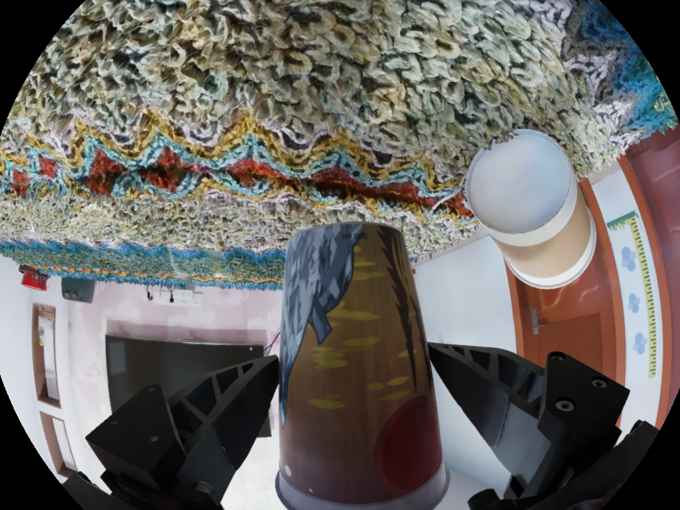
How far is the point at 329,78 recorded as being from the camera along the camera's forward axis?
2.79 inches

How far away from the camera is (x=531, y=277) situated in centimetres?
12.3

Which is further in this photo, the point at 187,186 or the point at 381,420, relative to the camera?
the point at 187,186

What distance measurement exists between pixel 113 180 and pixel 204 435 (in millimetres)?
131

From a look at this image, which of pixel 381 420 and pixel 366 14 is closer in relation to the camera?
pixel 366 14

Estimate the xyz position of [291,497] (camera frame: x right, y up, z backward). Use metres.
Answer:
(-0.021, -0.101, -0.068)

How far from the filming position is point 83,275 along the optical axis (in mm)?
288

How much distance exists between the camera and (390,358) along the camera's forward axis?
78 millimetres

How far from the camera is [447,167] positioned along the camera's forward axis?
0.123 meters

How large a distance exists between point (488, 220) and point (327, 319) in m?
0.083

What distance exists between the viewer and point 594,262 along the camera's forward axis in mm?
1077

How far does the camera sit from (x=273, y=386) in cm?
9.8

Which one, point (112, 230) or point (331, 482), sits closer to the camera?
point (331, 482)

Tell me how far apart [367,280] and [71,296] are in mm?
1800

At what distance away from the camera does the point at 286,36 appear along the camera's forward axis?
5.3 cm

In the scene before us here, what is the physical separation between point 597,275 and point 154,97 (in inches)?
81.88

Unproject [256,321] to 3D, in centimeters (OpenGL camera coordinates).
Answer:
(-54.7, -43.7, -153.6)
